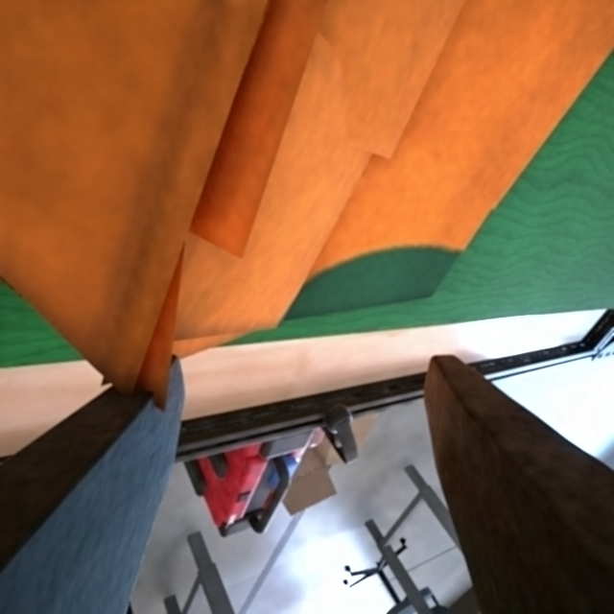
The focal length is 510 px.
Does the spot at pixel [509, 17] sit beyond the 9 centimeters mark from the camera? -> yes
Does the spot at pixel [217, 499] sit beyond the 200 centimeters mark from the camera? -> no
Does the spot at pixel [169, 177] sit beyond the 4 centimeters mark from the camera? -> yes
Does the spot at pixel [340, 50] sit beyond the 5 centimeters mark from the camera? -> yes
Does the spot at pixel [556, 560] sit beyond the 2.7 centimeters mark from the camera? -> yes
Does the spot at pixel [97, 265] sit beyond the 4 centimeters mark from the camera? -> yes
